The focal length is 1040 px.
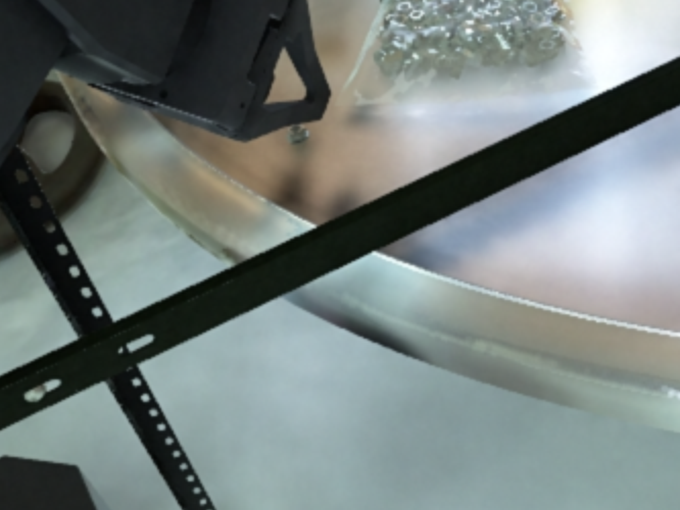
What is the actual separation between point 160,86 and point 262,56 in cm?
4.2

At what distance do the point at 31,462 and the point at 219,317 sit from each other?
0.687 m

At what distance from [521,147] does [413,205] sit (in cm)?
5.3

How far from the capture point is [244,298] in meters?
0.432

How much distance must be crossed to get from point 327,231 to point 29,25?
14.5cm

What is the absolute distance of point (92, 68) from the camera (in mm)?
376

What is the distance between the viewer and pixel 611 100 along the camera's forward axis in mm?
445

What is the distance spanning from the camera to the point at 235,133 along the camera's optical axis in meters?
0.415

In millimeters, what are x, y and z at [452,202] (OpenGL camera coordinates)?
(48, 22, -446)

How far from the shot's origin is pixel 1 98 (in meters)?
0.336

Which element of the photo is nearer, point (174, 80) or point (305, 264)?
point (174, 80)

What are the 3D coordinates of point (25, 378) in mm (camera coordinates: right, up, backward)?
(-123, -48, -409)

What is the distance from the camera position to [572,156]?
459mm

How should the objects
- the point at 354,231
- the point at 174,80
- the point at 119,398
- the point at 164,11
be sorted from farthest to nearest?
1. the point at 119,398
2. the point at 354,231
3. the point at 174,80
4. the point at 164,11

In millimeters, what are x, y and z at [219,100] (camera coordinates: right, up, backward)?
(-44, 57, -388)

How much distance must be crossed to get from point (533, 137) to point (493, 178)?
0.96 inches

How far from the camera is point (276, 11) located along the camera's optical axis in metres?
0.393

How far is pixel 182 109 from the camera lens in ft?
1.301

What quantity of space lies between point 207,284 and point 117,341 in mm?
42

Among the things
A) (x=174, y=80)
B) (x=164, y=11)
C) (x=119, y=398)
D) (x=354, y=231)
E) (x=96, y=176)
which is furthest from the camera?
(x=96, y=176)

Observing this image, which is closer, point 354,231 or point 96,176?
point 354,231

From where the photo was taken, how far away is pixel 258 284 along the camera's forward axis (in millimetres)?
429
